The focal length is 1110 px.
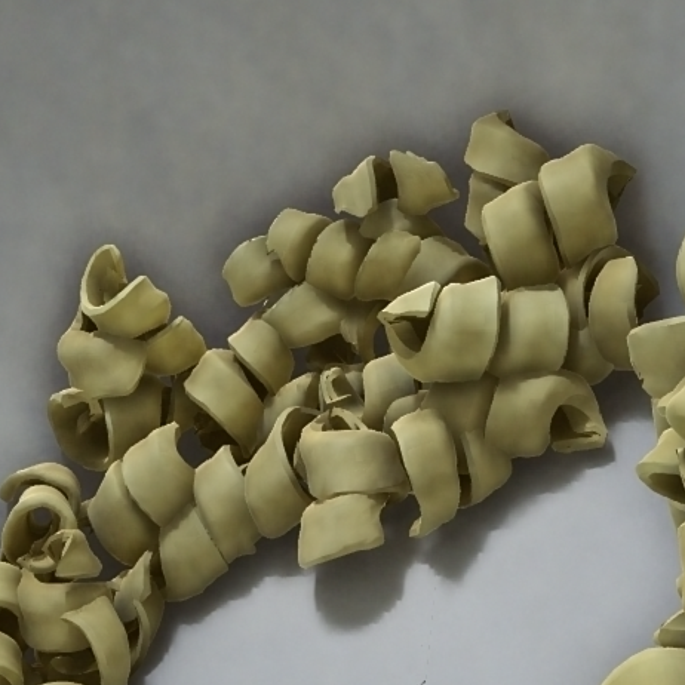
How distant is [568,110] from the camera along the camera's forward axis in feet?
0.66

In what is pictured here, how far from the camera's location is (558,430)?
0.19 m

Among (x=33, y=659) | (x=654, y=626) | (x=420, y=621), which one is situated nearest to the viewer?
(x=654, y=626)

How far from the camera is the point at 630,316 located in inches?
6.98

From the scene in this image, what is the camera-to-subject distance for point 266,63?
22.3 centimetres

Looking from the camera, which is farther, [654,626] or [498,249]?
[498,249]

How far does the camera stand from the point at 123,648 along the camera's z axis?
0.630 ft

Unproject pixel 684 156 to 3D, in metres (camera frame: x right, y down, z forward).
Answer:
(0.057, -0.031, 0.187)

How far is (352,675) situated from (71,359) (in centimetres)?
8.0

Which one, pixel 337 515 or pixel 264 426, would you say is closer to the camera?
pixel 337 515

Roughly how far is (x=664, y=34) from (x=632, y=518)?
7.9 centimetres

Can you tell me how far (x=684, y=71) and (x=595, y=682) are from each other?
0.10 metres

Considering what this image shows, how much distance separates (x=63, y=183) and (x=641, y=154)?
0.375ft

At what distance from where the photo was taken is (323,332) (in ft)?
0.70

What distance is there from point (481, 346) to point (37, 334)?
9.6cm

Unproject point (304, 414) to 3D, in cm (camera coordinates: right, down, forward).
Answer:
(-0.7, 1.3, 20.7)

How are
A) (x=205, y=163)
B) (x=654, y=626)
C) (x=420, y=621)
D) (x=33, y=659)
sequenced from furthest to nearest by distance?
(x=205, y=163), (x=33, y=659), (x=420, y=621), (x=654, y=626)

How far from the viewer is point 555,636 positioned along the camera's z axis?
0.16 metres

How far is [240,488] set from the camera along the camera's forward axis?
0.20m

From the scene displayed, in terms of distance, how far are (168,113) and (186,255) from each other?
0.03m

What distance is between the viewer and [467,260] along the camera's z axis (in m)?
0.21

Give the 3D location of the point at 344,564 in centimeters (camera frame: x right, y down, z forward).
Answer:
(0.0, 3.9, 19.5)
